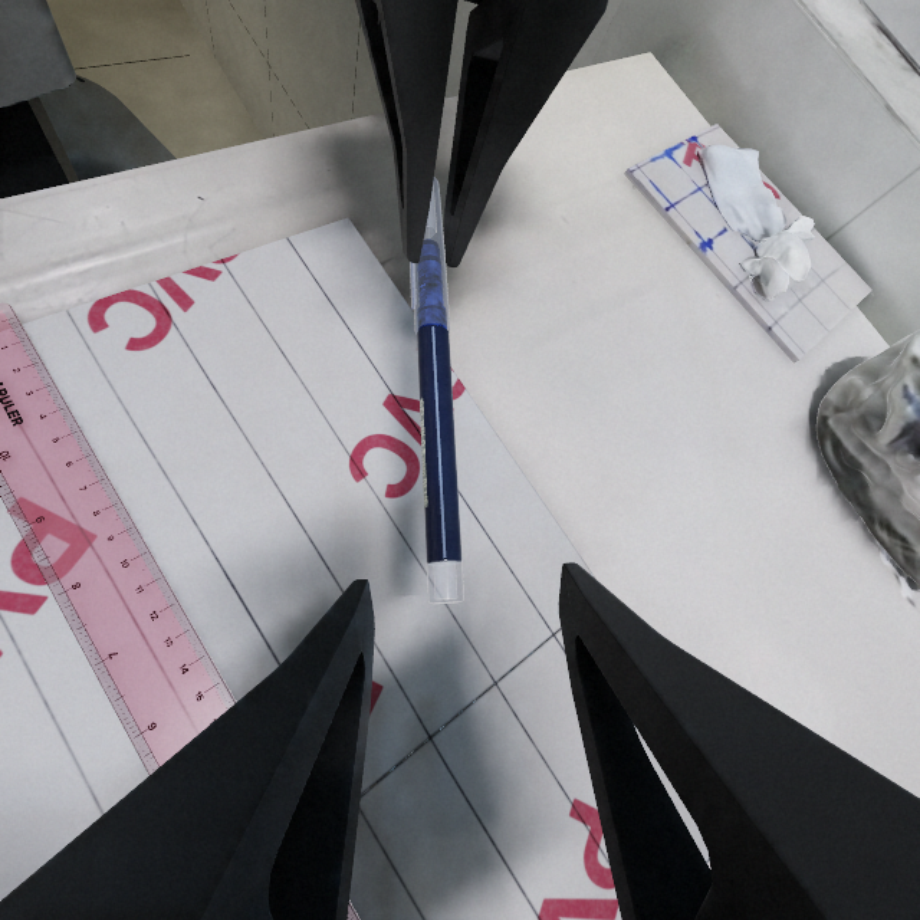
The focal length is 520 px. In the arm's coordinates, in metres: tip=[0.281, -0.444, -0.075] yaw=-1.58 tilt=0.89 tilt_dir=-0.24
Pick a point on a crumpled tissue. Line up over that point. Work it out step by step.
Crumpled tissue: pixel (789, 250)
Where the gripper would land: (440, 601)
Offset right in the picture ≈ 0.229 m
Offset up in the picture ≈ 0.194 m
Picture right, in the arm's axes = (cos(yaw), sin(yaw)) = (cos(-1.58), sin(-1.58)) = (-0.009, -1.000)
Picture up, in the arm's axes = (-sin(yaw), cos(yaw)) = (1.000, -0.009)
Move = offset right · picture right + offset up · picture up = 0.229 · (-0.009, -1.000) + 0.194 · (1.000, -0.009) = (0.192, -0.231) m
Target = tip + move = (0.281, -0.444) + (0.192, -0.231) = (0.473, -0.675) m
Distance to move = √(0.192² + (-0.231)²) = 0.300 m
Lined up before the move (within 0.02 m)? 0.300 ≥ 0.02, so no
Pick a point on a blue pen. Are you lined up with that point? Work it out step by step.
Blue pen: pixel (440, 562)
Where the gripper would land: (440, 601)
Offset right in the picture ≈ 0.001 m
Offset up in the picture ≈ 0.010 m
Picture right, in the arm's axes = (cos(yaw), sin(yaw)) = (cos(-1.58), sin(-1.58)) = (-0.009, -1.000)
Picture up, in the arm's axes = (-sin(yaw), cos(yaw)) = (1.000, -0.009)
Move = offset right · picture right + offset up · picture up = 0.001 · (-0.009, -1.000) + 0.010 · (1.000, -0.009) = (0.010, -0.001) m
Target = tip + move = (0.281, -0.444) + (0.010, -0.001) = (0.291, -0.445) m
Distance to move = √(0.010² + (-0.001)²) = 0.010 m
Lined up (within 0.02 m)? 0.010 < 0.02, so yes
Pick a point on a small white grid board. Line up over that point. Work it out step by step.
Small white grid board: pixel (828, 283)
Where the gripper would land: (440, 601)
Offset right in the picture ≈ 0.277 m
Offset up in the picture ≈ 0.192 m
Picture right, in the arm's axes = (cos(yaw), sin(yaw)) = (cos(-1.58), sin(-1.58)) = (-0.009, -1.000)
Picture up, in the arm's axes = (-sin(yaw), cos(yaw)) = (1.000, -0.009)
Move = offset right · picture right + offset up · picture up = 0.277 · (-0.009, -1.000) + 0.192 · (1.000, -0.009) = (0.190, -0.279) m
Target = tip + move = (0.281, -0.444) + (0.190, -0.279) = (0.471, -0.723) m
Distance to move = √(0.190² + (-0.279)²) = 0.338 m
Lined up before the move (within 0.02 m)? 0.338 ≥ 0.02, so no
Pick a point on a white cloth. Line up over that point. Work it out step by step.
White cloth: pixel (741, 164)
Where the gripper would land: (440, 601)
Offset right in the picture ≈ 0.219 m
Offset up in the picture ≈ 0.264 m
Picture right, in the arm's axes = (cos(yaw), sin(yaw)) = (cos(-1.58), sin(-1.58)) = (-0.009, -1.000)
Picture up, in the arm's axes = (-sin(yaw), cos(yaw)) = (1.000, -0.009)
Move = offset right · picture right + offset up · picture up = 0.219 · (-0.009, -1.000) + 0.264 · (1.000, -0.009) = (0.262, -0.221) m
Target = tip + move = (0.281, -0.444) + (0.262, -0.221) = (0.543, -0.665) m
Distance to move = √(0.262² + (-0.221)²) = 0.343 m
Lined up before the move (within 0.02 m)? 0.343 ≥ 0.02, so no
